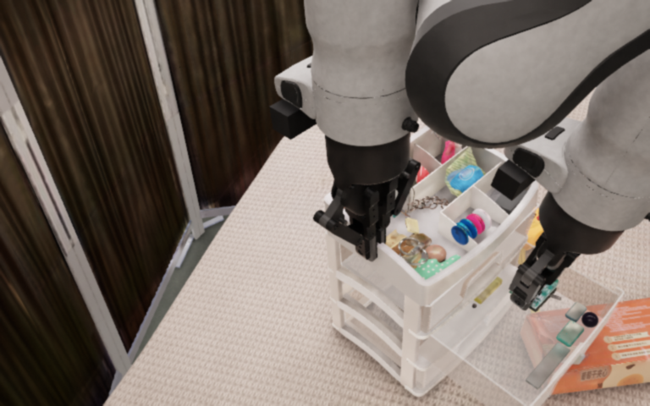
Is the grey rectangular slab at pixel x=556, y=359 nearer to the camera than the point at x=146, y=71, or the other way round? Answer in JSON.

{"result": "grey rectangular slab at pixel x=556, y=359"}

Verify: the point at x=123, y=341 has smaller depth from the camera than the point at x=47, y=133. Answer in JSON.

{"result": false}

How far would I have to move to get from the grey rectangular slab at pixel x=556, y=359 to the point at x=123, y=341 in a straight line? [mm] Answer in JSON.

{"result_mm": 1186}

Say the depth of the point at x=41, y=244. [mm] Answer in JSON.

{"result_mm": 1124}

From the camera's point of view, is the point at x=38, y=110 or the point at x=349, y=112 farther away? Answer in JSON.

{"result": "point at x=38, y=110"}

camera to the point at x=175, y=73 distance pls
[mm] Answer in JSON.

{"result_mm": 1572}

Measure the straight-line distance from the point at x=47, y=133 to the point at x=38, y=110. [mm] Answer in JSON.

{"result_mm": 52}

